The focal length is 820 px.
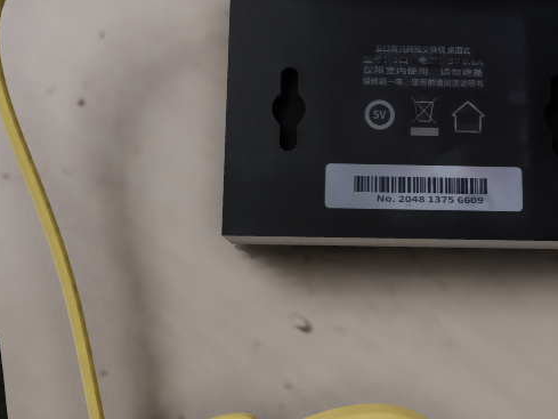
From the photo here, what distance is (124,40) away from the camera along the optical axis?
19.6 centimetres

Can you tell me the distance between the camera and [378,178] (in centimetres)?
16.7

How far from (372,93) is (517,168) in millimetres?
34

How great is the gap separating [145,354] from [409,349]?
0.193 ft

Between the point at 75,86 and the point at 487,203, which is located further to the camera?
the point at 75,86

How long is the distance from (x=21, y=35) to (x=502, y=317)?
0.129 m

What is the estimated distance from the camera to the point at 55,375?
0.187 meters

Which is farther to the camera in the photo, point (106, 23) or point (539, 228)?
point (106, 23)

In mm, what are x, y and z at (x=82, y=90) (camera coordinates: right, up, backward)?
(-45, 28, -194)

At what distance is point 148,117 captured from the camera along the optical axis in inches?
7.61

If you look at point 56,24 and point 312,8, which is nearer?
point 312,8

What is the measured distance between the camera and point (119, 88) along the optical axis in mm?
194

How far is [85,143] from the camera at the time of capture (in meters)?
0.193

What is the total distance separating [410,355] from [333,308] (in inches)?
0.79

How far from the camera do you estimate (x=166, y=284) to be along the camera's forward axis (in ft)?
0.619

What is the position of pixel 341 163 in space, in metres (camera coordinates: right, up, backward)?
(0.013, 0.009, -0.168)

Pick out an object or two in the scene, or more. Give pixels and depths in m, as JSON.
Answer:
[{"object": "black network box", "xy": [374, 150], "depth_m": 0.168}]

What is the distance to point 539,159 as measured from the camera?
166 millimetres
